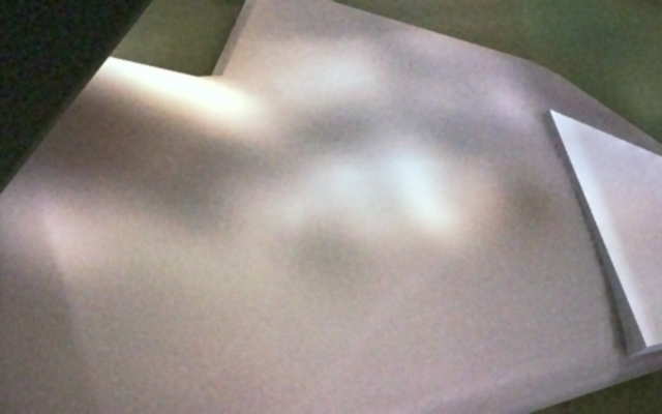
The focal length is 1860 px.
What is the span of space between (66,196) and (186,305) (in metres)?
0.040

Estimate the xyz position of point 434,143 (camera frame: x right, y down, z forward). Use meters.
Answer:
(0.029, -0.018, 0.518)

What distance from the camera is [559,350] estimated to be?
515 mm

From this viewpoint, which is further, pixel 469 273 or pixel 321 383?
pixel 469 273

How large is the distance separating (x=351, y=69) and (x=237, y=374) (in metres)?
0.102

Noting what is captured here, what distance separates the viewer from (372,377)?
1.575ft

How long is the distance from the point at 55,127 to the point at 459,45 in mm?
138

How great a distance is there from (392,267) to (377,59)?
0.065 meters

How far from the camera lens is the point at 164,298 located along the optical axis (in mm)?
459

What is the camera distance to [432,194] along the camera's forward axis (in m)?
0.510

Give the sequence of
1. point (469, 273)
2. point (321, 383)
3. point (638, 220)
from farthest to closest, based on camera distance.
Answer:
1. point (638, 220)
2. point (469, 273)
3. point (321, 383)

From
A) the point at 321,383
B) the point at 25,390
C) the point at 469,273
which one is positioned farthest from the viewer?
the point at 469,273

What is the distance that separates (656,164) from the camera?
21.79 inches

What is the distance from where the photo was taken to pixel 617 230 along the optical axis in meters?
0.535

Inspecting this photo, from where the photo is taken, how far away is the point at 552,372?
1.681 ft

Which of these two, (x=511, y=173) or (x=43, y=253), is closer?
(x=43, y=253)

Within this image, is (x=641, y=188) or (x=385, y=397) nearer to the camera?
(x=385, y=397)

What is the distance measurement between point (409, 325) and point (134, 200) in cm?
8.1

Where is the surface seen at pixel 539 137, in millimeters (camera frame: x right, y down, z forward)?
(60, -20, 540)

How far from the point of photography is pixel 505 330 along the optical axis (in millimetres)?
507

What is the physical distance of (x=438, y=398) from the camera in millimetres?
490

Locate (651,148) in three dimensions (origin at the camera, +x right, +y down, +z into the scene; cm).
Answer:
(9.7, -1.8, 56.6)

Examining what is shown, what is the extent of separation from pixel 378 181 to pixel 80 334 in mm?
100
